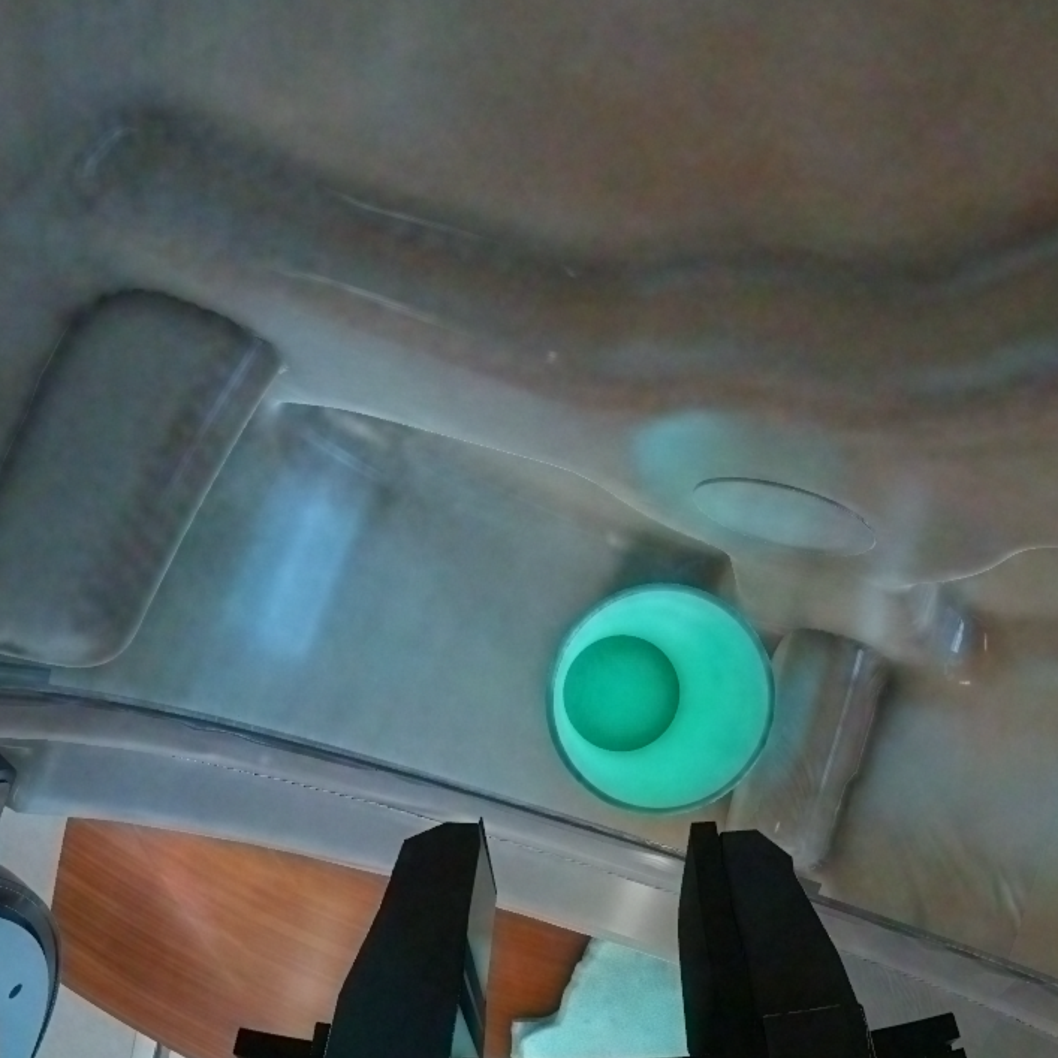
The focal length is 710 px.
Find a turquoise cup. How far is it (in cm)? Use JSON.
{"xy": [702, 716], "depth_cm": 18.0}
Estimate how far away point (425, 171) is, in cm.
7.8
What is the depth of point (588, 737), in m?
0.200
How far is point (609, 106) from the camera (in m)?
0.060
